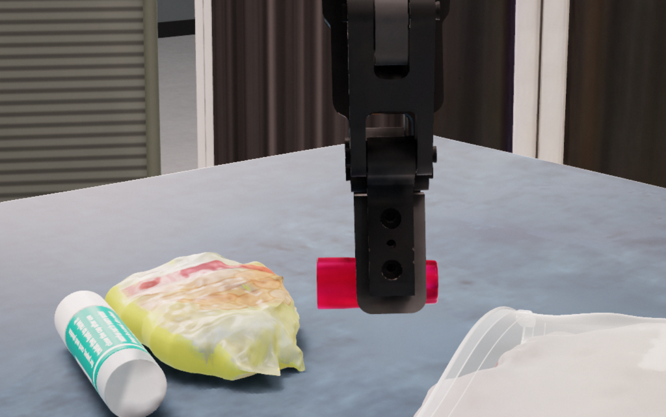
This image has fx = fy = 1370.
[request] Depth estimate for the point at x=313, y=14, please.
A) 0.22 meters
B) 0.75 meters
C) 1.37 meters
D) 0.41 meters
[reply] C
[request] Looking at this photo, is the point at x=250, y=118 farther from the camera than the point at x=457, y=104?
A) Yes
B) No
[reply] A
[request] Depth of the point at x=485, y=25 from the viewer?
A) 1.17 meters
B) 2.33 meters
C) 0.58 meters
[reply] A
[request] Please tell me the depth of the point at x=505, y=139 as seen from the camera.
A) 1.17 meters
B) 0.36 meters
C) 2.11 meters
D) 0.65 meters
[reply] A
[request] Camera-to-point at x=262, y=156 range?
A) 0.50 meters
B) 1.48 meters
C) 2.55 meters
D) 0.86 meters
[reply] B
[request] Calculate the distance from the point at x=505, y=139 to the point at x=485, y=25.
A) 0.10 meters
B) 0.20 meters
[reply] A
